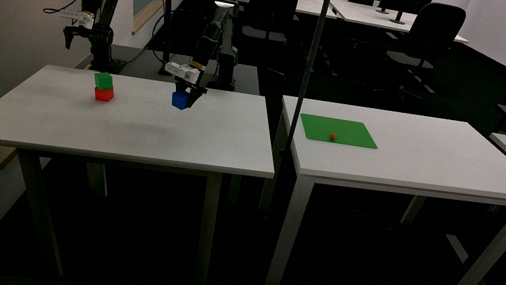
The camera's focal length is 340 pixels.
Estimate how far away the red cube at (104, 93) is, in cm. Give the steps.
Real span ≈ 6.9 cm
Edge pixels: (95, 94), (113, 93)
Apparent span = √((113 − 95)² + (94 − 93)²) = 18 px
Depth = focal length × real span ÷ apparent span = 340 × 6.9 ÷ 18 = 130.3 cm
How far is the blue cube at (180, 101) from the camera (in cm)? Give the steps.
Real span ≈ 7.8 cm
Edge pixels: (180, 89), (180, 110)
Apparent span = 110 − 89 = 21 px
Depth = focal length × real span ÷ apparent span = 340 × 7.8 ÷ 21 = 126.3 cm
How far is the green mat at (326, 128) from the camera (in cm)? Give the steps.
Real span ≈ 30.1 cm
Edge pixels: (303, 125), (370, 136)
Apparent span = √((370 − 303)² + (136 − 125)²) = 68 px
Depth = focal length × real span ÷ apparent span = 340 × 30.1 ÷ 68 = 150.5 cm
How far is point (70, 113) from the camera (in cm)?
121.3
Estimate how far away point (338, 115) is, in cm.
158.3
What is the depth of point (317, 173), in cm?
118.0
